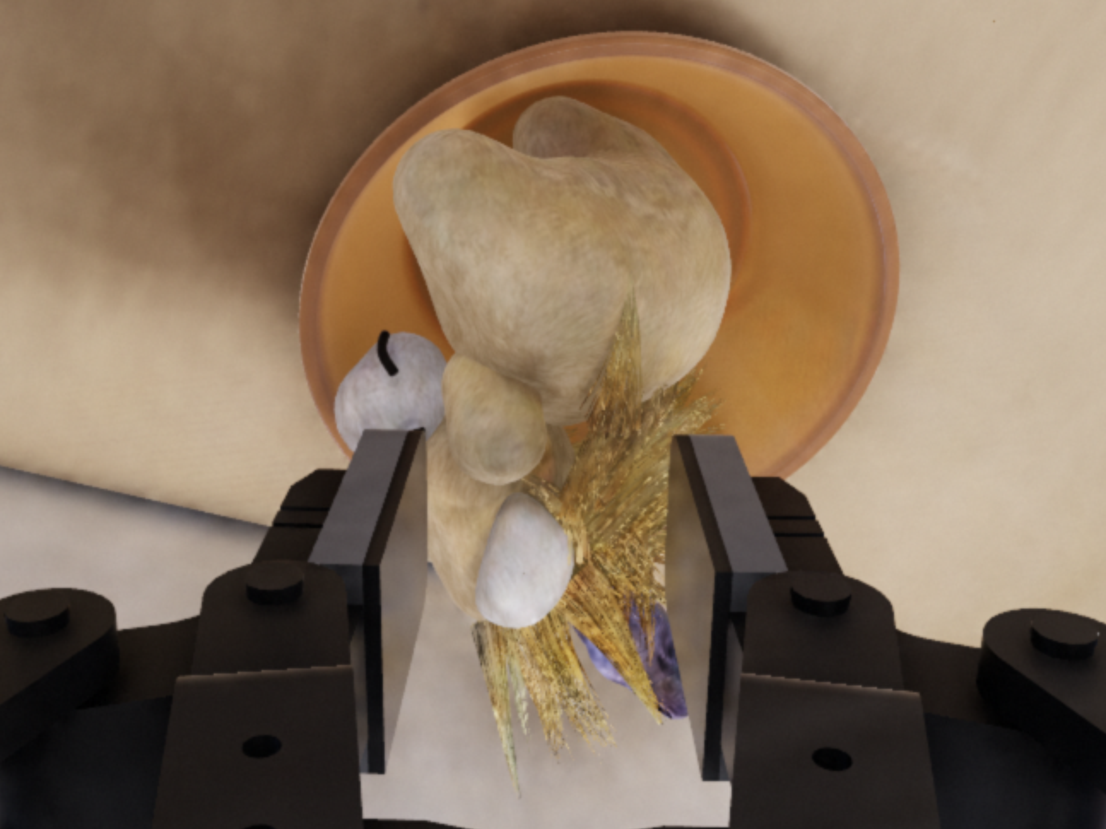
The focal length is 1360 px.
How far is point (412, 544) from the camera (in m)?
0.15
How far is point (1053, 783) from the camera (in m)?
0.11
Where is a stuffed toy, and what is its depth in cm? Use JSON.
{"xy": [616, 250], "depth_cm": 15.1}
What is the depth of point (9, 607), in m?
0.11
